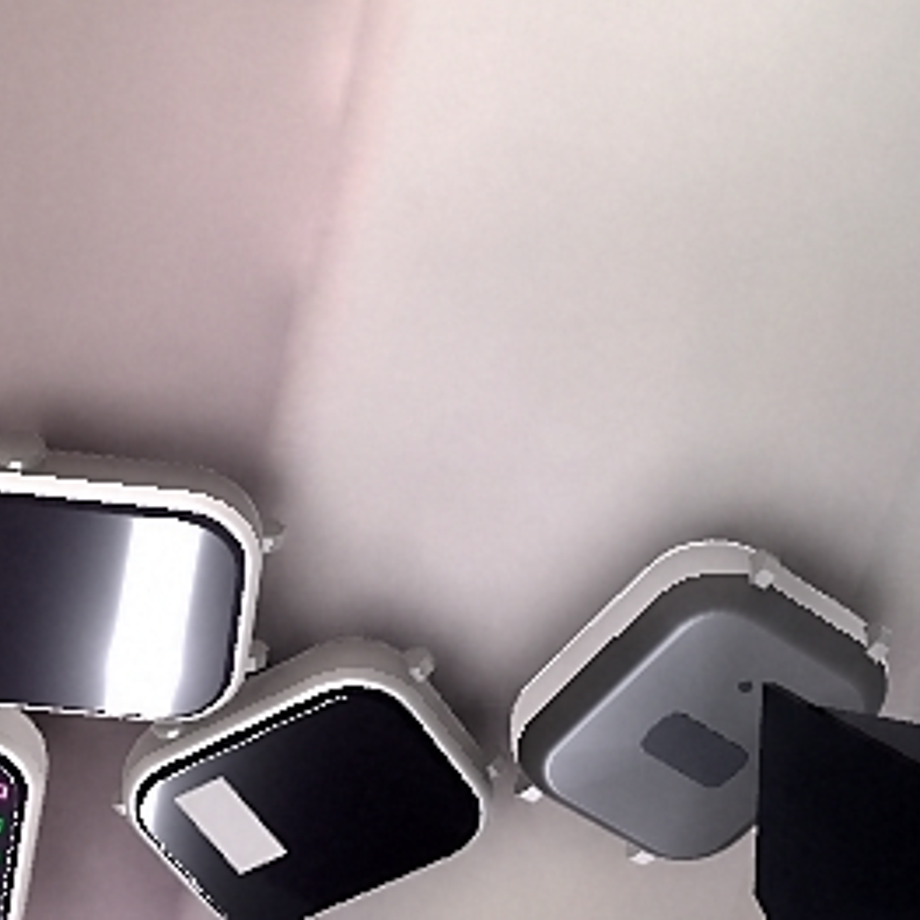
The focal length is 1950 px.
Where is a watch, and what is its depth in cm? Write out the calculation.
Pixel: (659, 760)
Opposite edges: (579, 815), (815, 591)
Apparent size = √((815 - 579)² + (815 - 591)²) = 325 px
Actual size ≈ 4.4 cm
Depth = focal length · actual size / apparent size = 1950 · 4.4 / 325 = 26.4 cm
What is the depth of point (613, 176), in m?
0.226
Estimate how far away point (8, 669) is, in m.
0.246
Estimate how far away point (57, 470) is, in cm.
23.6
